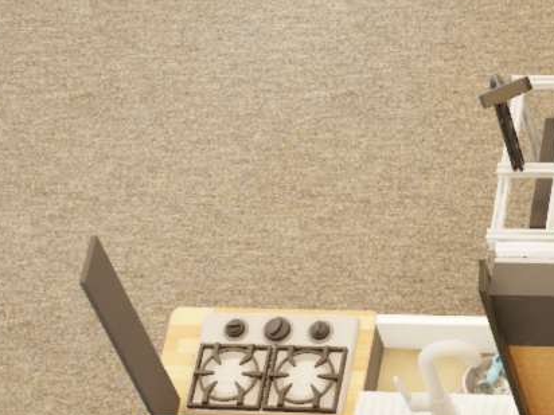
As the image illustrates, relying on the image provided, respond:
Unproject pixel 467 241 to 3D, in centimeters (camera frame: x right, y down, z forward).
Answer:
(38.6, 6.8, 560.8)

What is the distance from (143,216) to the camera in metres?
5.845

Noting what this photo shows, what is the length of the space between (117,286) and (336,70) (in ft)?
4.865

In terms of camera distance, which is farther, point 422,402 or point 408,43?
point 408,43

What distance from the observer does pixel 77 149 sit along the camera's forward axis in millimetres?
5997

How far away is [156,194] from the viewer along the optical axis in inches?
231.18

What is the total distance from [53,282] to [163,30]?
2.244 feet

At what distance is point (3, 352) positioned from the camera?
5.726 meters

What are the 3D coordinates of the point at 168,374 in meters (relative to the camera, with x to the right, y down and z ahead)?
(-0.194, 0.299, 4.938)

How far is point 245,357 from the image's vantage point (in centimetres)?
488.1

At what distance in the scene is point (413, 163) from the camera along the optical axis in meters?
5.755

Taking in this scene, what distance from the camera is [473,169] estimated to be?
5.708 m

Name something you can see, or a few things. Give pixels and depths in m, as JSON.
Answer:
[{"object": "tap spout", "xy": [459, 348], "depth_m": 4.563}]

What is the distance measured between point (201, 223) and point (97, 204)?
247 millimetres

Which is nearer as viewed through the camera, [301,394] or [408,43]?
[301,394]

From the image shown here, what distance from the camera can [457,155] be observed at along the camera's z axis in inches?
225.97

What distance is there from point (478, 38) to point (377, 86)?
0.786ft

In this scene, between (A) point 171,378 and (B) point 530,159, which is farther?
(B) point 530,159
